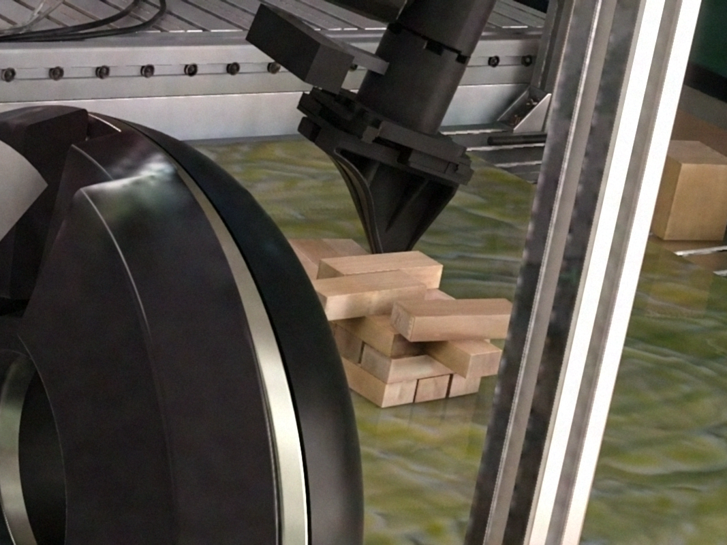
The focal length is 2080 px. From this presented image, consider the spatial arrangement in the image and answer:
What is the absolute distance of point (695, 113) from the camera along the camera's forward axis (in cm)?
218.1

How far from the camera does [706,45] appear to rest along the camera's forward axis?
7.484ft

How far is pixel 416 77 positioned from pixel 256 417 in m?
0.696

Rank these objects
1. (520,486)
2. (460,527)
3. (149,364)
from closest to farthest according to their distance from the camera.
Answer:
(149,364) < (520,486) < (460,527)

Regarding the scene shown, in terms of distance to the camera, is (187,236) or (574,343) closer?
(187,236)

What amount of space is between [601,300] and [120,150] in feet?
0.588

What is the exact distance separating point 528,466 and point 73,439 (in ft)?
0.559

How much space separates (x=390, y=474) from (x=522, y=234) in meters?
0.462

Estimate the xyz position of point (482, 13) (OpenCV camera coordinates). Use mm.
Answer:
(74, -161, 1293)

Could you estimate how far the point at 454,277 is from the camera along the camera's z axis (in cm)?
140.5

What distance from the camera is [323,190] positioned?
153.5cm

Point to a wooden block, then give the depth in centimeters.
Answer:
(462, 314), 116.3 centimeters

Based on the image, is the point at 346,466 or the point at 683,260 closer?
the point at 346,466

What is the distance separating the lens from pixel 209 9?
1694 millimetres

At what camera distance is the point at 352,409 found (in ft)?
2.158

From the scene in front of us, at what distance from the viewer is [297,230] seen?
143.9 cm

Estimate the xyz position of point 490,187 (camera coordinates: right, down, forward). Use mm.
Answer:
(99, -66, 1618)

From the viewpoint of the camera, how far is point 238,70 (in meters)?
1.609
